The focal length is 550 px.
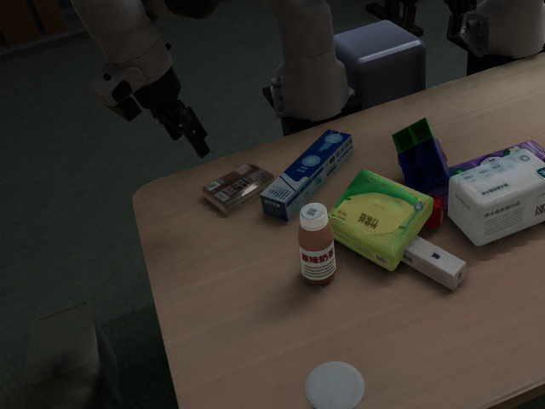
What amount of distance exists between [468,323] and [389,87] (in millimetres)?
807

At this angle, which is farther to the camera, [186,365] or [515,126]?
[515,126]

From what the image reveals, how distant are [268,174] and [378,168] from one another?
0.207 meters

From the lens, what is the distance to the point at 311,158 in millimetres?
1024

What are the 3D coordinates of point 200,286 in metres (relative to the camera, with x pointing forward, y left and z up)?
(0.875, 0.114, -0.130)

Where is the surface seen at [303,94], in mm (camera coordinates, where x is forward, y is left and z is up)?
(1171, -66, 234)

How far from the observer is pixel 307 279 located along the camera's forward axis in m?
0.834

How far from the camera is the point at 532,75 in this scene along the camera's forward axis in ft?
3.955

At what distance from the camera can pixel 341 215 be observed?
2.867 feet

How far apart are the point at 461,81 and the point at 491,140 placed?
0.244m

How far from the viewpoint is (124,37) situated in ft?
2.558

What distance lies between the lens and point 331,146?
1.045 metres

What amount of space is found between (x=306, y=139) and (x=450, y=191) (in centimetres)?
37.6

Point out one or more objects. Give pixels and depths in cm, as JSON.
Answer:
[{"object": "brown drink bottle", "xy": [311, 249], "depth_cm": 79.0}, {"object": "white tissue pack", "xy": [516, 204], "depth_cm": 81.3}, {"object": "brown package", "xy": [243, 177], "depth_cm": 104.6}]

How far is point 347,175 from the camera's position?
1038 mm

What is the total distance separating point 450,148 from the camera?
41.28 inches

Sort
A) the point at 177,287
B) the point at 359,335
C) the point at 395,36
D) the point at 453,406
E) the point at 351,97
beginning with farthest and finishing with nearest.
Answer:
the point at 395,36
the point at 351,97
the point at 177,287
the point at 359,335
the point at 453,406

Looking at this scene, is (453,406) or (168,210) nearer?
(453,406)
